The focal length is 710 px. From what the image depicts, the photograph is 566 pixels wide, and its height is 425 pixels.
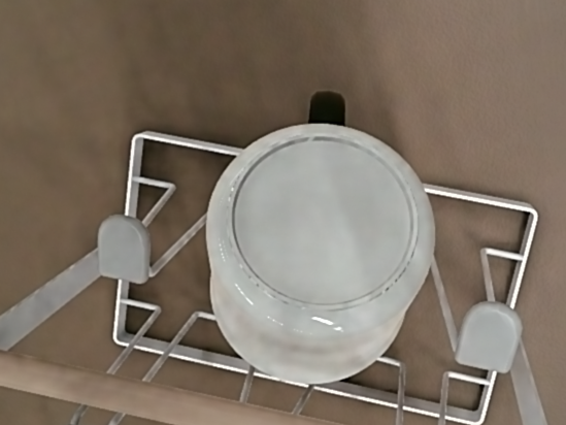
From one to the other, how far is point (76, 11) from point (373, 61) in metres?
0.170

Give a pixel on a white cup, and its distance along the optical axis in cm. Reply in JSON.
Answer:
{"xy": [299, 297], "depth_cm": 24.6}

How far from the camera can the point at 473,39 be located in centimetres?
37.0

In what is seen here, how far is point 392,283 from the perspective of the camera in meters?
0.247

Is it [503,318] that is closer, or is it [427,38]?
[503,318]

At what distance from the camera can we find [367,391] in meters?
0.421

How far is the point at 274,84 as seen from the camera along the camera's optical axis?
39.4cm

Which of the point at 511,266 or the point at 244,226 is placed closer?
the point at 244,226

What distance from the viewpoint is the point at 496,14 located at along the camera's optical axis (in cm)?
36.5

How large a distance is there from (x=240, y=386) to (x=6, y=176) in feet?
0.634

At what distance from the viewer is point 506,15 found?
364 millimetres

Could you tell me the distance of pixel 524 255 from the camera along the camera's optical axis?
37.7 cm

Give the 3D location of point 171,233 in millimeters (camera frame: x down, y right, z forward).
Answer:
(13, -67, 426)

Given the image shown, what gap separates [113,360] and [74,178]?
4.67 inches

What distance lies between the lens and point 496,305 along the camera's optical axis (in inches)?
9.40

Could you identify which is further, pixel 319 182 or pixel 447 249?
pixel 447 249

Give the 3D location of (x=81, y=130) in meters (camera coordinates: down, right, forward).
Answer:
(-0.048, -0.118, 0.421)

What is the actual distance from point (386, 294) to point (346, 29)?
7.24 inches
